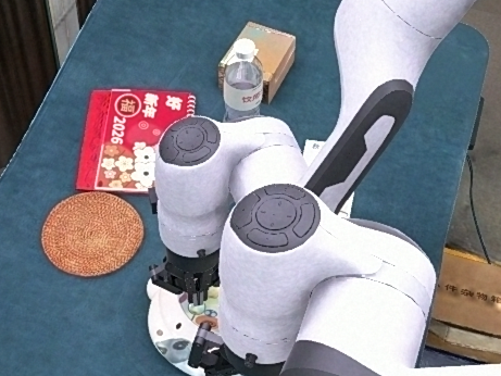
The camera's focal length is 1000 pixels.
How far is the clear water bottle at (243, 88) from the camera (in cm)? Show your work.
True span ~ 5.9 cm
Edges: (224, 88), (262, 89)
Span in the image = sqrt((262 - 224)**2 + (89 - 88)**2) = 38 px
Distance = focal length * true span / span in the image = 1000 * 5.9 / 38 = 155.3 cm
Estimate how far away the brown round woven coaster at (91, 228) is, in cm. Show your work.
True span ~ 15.8 cm
Edges: (41, 233), (143, 233)
Span in the image = 143 - 41 = 102 px
Distance = focal length * true span / span in the image = 1000 * 15.8 / 102 = 154.9 cm
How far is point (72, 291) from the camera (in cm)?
149.7
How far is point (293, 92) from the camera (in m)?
1.714
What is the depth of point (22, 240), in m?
1.547
